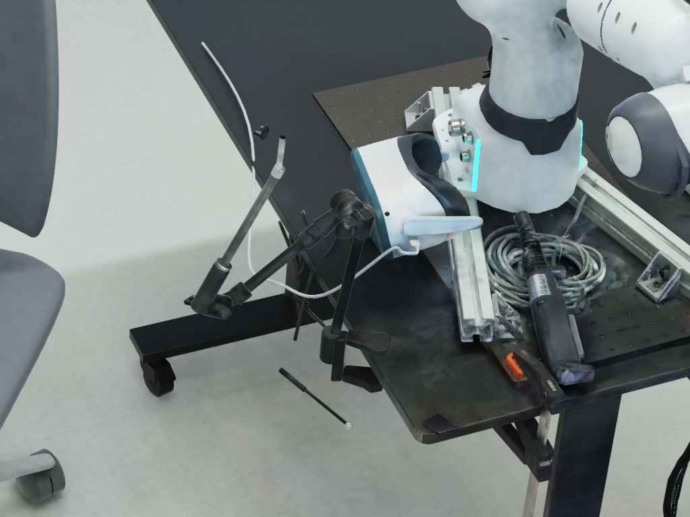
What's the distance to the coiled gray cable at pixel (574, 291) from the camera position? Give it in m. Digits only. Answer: 3.02
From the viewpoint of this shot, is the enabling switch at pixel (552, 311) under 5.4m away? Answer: yep
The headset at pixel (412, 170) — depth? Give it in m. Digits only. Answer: 2.97
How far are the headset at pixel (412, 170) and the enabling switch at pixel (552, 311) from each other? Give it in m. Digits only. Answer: 0.24
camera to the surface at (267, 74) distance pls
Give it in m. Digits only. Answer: 3.35
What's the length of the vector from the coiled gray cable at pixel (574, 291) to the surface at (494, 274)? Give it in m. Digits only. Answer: 0.10
